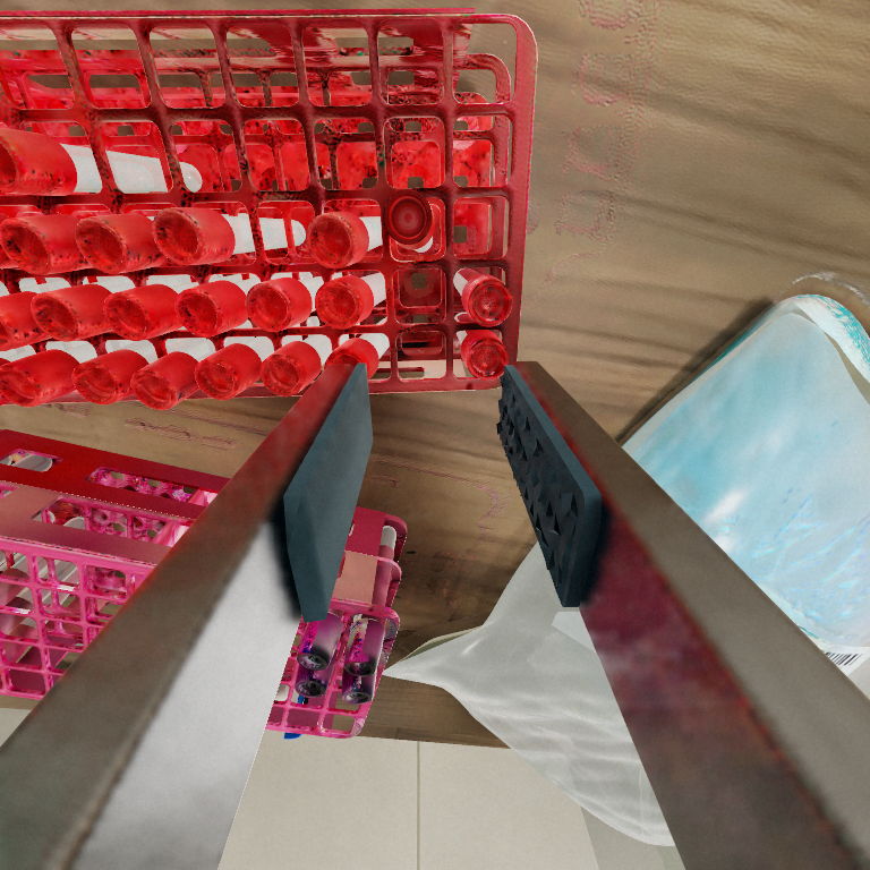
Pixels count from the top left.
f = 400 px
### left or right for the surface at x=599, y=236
right

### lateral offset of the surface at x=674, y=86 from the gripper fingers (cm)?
right by 10.4 cm

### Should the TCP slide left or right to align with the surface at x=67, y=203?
left

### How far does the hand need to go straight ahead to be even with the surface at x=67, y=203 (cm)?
4.8 cm

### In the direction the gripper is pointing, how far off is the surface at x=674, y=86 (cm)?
12.4 cm

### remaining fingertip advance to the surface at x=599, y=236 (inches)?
4.8 in

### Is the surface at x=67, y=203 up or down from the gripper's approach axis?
up

